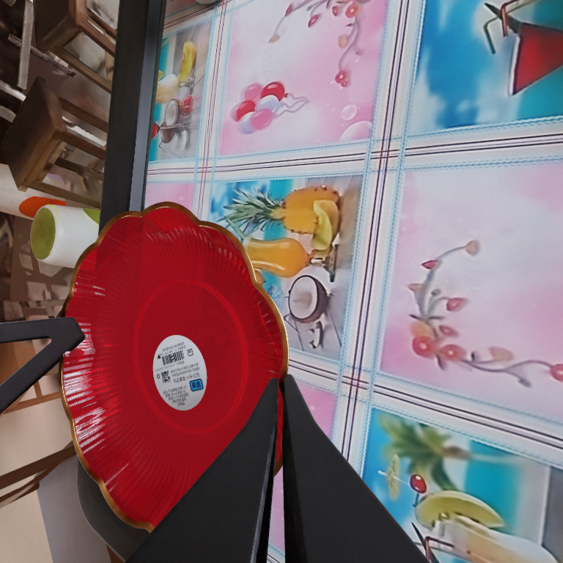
the point at 269,383 or the point at 161,204 in front:
the point at 269,383
the point at 271,476 depth (from camera):
8.5 cm
depth reading for the point at 188,550:
4.0 cm
true distance the point at 67,335 to the point at 271,476:
15.9 cm
the point at 302,397 depth from viewpoint:
8.4 cm
